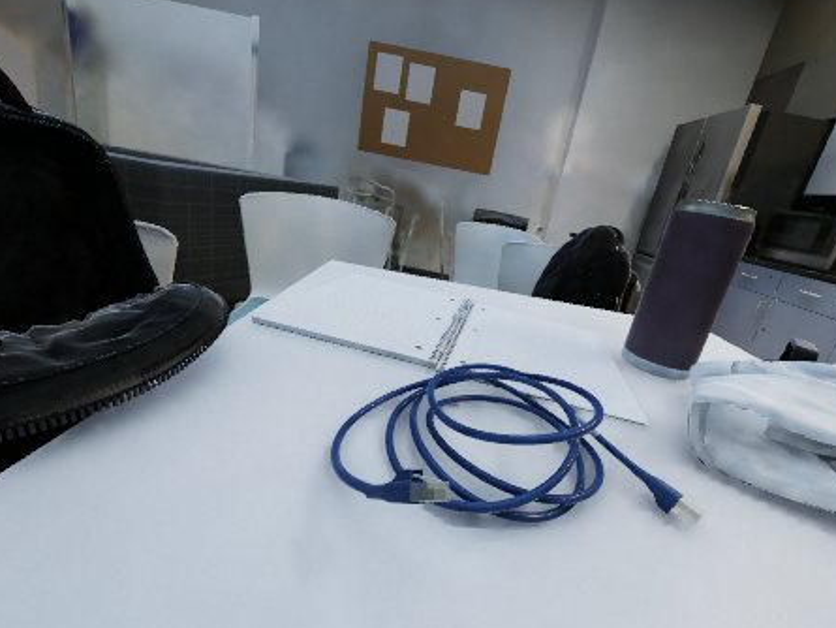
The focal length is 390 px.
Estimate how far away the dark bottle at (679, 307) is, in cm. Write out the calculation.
Real span ≈ 20.8 cm
Edge pixels: (654, 375), (719, 203)
Apparent span = sqrt((719 - 654)^2 + (375 - 203)^2) = 184 px
Depth = focal length * real span / apparent span = 390 * 20.8 / 184 = 44.1 cm
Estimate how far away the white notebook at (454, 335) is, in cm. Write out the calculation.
Real span ≈ 40.7 cm
Edge pixels: (300, 295), (623, 379)
Apparent span = sqrt((623 - 300)^2 + (379 - 295)^2) = 334 px
Depth = focal length * real span / apparent span = 390 * 40.7 / 334 = 47.5 cm
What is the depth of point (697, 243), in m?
0.438
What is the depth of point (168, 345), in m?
0.263
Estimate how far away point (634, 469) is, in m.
0.269
